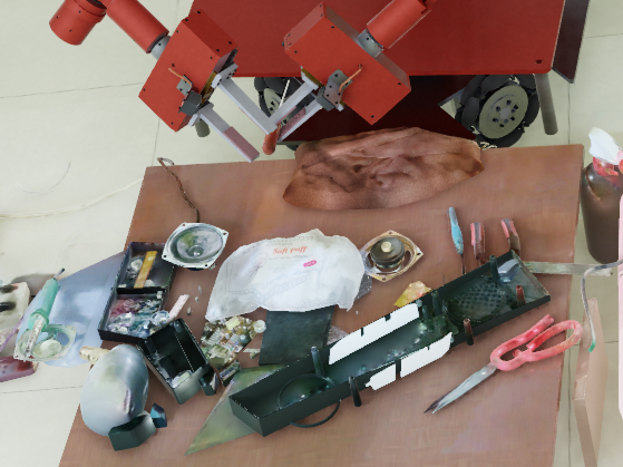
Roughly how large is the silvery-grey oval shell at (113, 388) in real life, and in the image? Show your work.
Actual span: about 13.8 cm
Edge pixels: (109, 351), (121, 450)
Span in pixels = sqrt((121 - 109)^2 + (450 - 351)^2) = 100 px
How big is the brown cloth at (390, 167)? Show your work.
Actual span: about 27.6 cm
Edge pixels: (288, 184), (480, 153)
Span in pixels = sqrt((480 - 288)^2 + (184 - 153)^2) = 194 px
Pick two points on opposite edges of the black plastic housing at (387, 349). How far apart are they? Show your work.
Actual span: about 44.5 cm
Edge pixels: (244, 423), (533, 275)
Span in pixels = sqrt((533 - 244)^2 + (423 - 275)^2) = 325 px
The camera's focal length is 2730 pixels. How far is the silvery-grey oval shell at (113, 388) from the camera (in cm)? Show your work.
Depth = focal length * actual span / span in pixels = 2730 * 13.8 / 100 = 376.7 cm
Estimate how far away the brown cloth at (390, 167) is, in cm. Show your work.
Depth = focal length * actual span / span in pixels = 2730 * 27.6 / 194 = 388.4 cm
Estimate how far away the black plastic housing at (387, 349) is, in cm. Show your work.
Depth = focal length * actual span / span in pixels = 2730 * 44.5 / 325 = 373.8 cm
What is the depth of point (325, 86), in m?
3.576
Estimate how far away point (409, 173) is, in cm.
385.7
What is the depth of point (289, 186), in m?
3.888
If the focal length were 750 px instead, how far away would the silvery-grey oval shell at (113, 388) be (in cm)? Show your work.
Depth = focal length * actual span / span in pixels = 750 * 13.8 / 100 = 103.5 cm
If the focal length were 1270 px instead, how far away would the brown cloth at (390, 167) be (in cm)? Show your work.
Depth = focal length * actual span / span in pixels = 1270 * 27.6 / 194 = 180.7 cm
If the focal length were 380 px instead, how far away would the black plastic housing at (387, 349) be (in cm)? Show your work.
Depth = focal length * actual span / span in pixels = 380 * 44.5 / 325 = 52.0 cm
